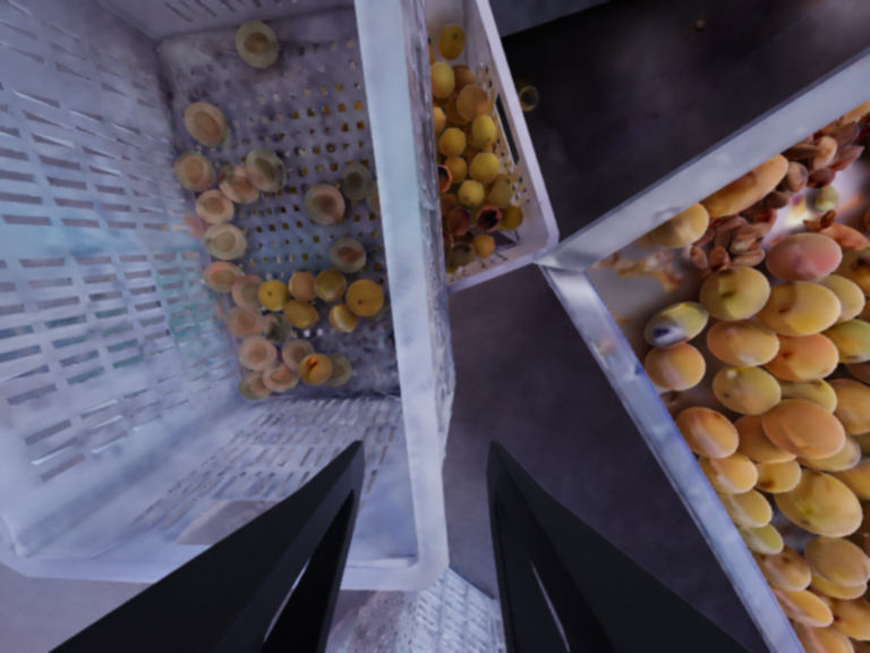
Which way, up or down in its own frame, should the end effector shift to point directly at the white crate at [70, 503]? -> Down.
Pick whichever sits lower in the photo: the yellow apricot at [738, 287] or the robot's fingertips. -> The robot's fingertips.
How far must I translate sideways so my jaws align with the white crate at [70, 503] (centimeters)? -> 32.5 centimeters left.
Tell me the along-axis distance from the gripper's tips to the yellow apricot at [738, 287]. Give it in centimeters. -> 16.0 centimeters.
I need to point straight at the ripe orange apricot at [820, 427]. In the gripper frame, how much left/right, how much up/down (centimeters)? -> 29.0 centimeters right / 7.9 centimeters down.
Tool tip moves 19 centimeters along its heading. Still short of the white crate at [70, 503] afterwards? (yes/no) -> No.
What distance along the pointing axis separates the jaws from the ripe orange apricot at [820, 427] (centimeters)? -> 11.4 centimeters.
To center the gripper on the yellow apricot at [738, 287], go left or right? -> Right.
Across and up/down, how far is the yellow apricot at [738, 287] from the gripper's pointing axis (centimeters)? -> 23.4 centimeters right / 1.7 centimeters up.
